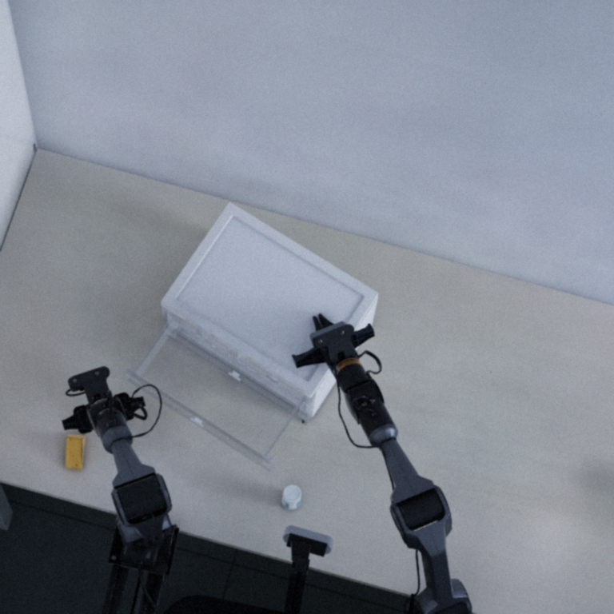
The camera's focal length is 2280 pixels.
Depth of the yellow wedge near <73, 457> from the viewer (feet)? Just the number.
14.9
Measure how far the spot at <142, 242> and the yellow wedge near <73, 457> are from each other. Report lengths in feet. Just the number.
1.6
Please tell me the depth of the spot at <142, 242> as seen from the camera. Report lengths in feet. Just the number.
15.4
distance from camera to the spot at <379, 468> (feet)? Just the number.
15.1
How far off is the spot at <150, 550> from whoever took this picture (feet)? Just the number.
14.4
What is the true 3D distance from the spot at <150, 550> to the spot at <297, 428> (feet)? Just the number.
1.4
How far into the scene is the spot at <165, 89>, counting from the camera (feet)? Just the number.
14.0
